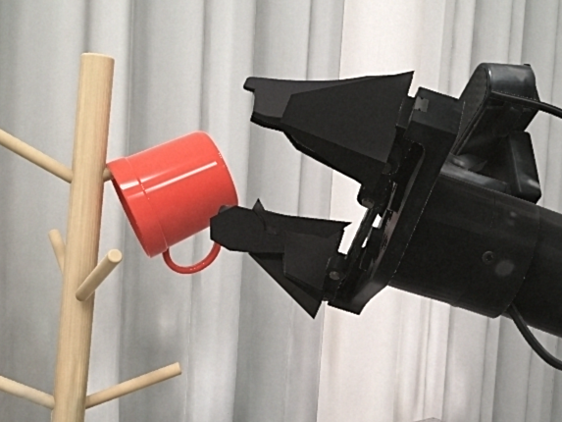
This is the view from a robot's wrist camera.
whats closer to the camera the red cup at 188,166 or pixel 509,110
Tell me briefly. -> Pixel 509,110 is in front.
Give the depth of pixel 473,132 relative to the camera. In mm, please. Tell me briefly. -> It's 392 mm away.
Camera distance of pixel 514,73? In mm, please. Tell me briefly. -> 377 mm or so.
